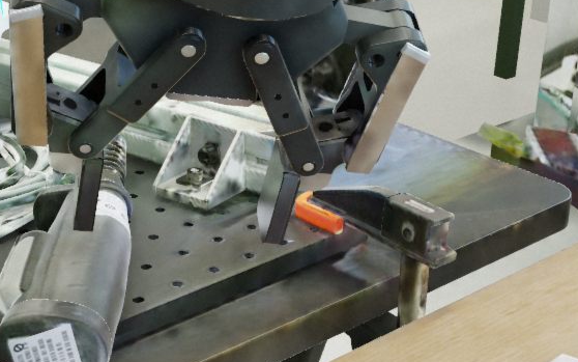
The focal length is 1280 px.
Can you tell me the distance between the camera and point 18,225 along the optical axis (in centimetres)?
69.6

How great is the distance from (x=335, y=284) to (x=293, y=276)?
2.4 centimetres

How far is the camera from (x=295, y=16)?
395 millimetres

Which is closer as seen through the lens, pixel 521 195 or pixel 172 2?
pixel 172 2

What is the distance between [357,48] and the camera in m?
0.44

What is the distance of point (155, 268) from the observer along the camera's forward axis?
670 millimetres

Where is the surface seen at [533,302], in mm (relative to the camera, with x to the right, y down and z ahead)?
(133, 66, 693)

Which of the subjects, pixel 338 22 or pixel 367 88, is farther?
pixel 367 88

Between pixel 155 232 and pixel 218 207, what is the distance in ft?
0.16

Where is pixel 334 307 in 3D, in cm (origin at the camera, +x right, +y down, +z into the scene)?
(2.4, 6.6, 66.9)

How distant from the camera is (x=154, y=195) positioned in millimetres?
755

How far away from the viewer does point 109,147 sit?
2.450ft

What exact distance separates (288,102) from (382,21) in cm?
4.3

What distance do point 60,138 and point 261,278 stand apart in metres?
0.25

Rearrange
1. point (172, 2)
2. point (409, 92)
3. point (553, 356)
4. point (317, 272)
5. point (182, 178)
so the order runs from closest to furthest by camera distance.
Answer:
point (172, 2) < point (409, 92) < point (553, 356) < point (317, 272) < point (182, 178)

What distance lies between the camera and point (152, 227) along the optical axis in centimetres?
71.5

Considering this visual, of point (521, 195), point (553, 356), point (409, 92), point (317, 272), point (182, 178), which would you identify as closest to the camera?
point (409, 92)

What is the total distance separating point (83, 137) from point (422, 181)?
0.41 metres

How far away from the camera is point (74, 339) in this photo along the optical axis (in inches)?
21.11

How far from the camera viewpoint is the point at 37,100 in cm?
42.7

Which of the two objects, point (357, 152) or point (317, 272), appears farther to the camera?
point (317, 272)

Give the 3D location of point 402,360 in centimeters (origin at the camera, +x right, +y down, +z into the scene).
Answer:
(5.6, 8.8, 63.1)

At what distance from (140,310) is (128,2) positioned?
9.82 inches
